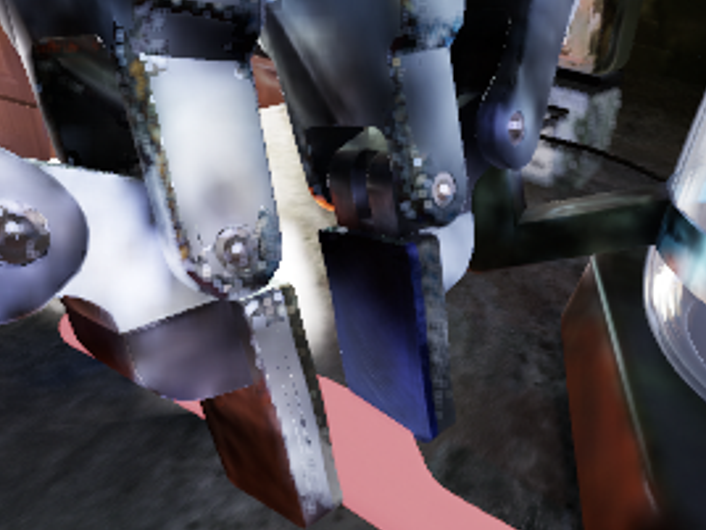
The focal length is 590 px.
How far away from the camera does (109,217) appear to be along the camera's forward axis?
7.0 cm

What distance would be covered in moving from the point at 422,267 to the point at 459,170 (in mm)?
16

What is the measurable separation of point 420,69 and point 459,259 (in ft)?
0.107

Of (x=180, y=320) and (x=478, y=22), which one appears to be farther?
(x=478, y=22)

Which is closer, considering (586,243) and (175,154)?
(175,154)

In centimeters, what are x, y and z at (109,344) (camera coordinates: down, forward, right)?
(1.0, 7.6, -2.5)

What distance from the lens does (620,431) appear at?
0.146m

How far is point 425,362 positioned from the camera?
3.84 inches

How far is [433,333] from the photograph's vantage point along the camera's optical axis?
9.8 cm

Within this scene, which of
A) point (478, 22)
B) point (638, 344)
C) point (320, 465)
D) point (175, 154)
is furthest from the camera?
point (638, 344)

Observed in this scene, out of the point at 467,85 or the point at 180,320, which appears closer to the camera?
the point at 180,320

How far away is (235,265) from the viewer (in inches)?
2.81

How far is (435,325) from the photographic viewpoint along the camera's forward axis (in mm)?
98

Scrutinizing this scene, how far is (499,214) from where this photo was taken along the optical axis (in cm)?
18.1

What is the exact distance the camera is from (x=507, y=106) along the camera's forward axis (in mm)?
97

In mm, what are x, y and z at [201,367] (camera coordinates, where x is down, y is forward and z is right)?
(13, 77, -16)

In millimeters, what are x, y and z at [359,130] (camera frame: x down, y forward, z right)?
(-22, 108, 3)

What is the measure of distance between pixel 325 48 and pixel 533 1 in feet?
0.118

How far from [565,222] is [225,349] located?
125mm

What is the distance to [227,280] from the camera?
7.1 cm

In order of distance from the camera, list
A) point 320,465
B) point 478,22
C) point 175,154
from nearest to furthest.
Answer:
point 175,154 < point 320,465 < point 478,22

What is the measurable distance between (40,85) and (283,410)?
0.045m

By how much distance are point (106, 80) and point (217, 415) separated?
4.5cm
